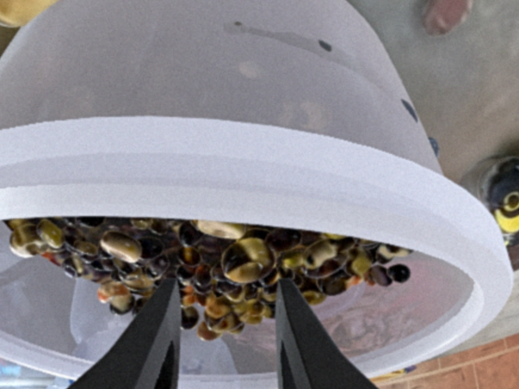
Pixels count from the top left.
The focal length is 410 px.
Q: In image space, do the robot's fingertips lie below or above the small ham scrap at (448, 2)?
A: The robot's fingertips appear below the small ham scrap at (448, 2) in the picture.
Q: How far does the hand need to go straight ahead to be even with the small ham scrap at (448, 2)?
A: 0.071 m ahead.
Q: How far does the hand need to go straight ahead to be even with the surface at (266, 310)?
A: 0.061 m ahead.
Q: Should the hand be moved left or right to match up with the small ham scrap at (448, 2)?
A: From what I can see, right.
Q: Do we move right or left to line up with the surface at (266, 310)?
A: The surface at (266, 310)? right.
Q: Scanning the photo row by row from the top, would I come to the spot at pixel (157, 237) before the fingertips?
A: Yes.
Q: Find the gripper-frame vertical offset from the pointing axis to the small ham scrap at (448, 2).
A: Nudge it 0.064 m up.
